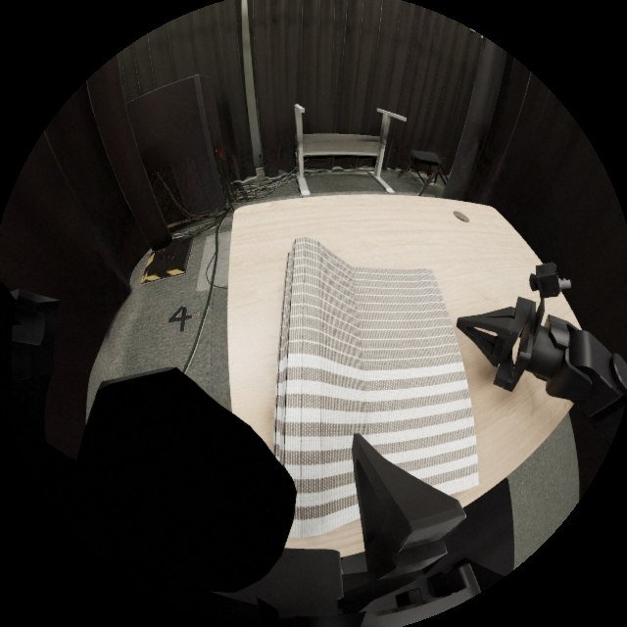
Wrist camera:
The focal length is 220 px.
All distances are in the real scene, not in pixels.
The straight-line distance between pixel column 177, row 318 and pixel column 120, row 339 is 0.409 m.
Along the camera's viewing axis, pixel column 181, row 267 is 1.181 m out.
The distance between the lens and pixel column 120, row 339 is 0.924 m.
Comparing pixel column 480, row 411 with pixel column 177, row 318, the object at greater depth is pixel column 177, row 318.
